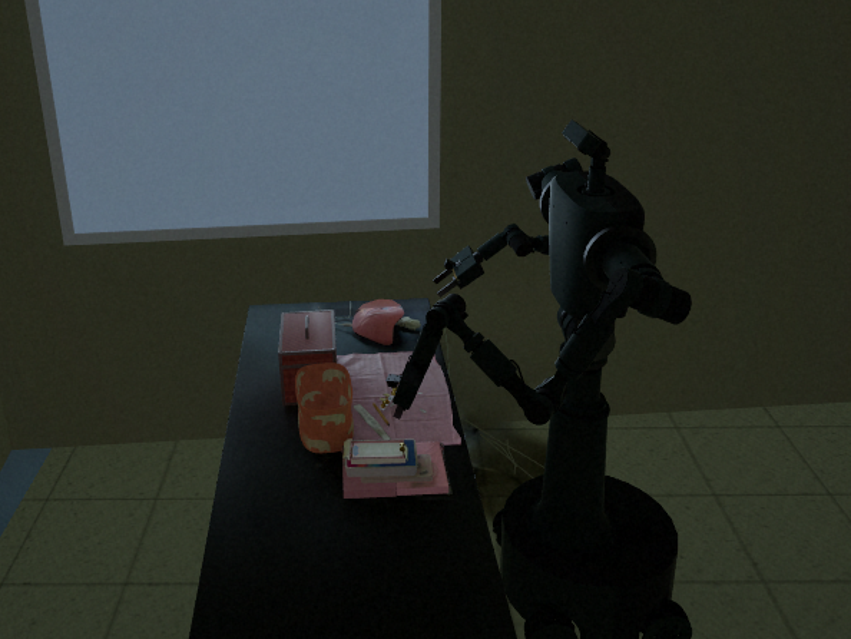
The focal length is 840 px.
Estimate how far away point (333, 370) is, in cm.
218.1
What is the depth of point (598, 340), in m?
1.755
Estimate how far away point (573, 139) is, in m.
2.002
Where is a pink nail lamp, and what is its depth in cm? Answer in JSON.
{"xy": [374, 323], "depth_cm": 251.4}
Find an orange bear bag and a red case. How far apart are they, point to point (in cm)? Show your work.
Orange bear bag: pixel (328, 396), depth ~ 221.0 cm
Red case: pixel (305, 328), depth ~ 223.6 cm
Offset in the image plane ~ 18.5 cm
Depth offset = 223.6 - 221.0 = 2.6 cm
Total distance = sqrt(offset in the image plane**2 + depth offset**2) = sqrt(18.5**2 + 2.6**2) = 18.7 cm
